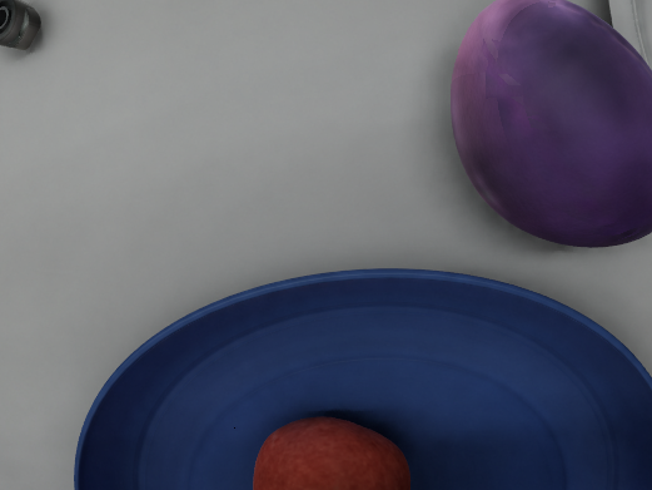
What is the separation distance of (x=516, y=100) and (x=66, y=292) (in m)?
0.183

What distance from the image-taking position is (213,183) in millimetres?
165

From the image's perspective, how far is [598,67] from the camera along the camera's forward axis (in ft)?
0.296

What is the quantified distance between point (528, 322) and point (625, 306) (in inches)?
2.10

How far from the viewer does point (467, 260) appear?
0.162 metres

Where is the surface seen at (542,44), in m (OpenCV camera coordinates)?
(0.052, -0.048, 0.096)

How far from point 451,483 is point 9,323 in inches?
8.28

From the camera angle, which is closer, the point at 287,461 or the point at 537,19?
the point at 537,19

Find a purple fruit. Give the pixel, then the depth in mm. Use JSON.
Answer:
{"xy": [519, 87], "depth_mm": 101}

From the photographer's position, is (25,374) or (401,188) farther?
(25,374)

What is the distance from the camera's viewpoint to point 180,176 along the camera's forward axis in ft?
0.543

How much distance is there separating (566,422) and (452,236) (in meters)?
0.093

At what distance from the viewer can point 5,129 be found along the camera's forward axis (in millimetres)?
169

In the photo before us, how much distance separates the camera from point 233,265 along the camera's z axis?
0.169 meters

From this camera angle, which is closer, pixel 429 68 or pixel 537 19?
pixel 537 19

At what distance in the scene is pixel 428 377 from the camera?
0.536ft

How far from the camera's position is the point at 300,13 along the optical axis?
15.3 cm

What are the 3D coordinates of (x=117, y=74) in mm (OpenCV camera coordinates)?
(-84, -66, 162)
